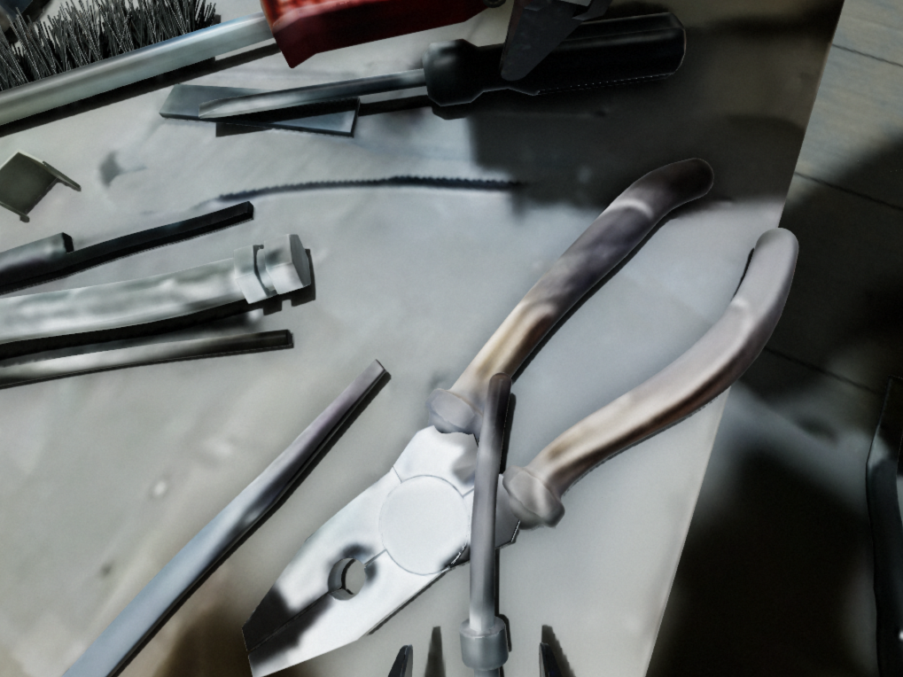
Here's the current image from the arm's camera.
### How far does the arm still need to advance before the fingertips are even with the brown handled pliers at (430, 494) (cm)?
2.7 cm.

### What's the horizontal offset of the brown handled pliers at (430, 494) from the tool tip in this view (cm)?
Left by 1.2 cm.

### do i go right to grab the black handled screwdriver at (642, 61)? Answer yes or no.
Yes.

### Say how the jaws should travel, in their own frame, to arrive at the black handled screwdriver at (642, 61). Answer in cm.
Right by 5.7 cm, up by 12.7 cm, forward by 10.6 cm.

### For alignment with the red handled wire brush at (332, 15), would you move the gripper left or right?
Left.

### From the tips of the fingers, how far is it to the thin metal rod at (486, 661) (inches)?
0.5 in.

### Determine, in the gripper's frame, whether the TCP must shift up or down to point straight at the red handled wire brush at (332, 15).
Up.

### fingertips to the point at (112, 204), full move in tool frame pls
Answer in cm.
Left by 12.6 cm, up by 7.9 cm, forward by 9.0 cm.

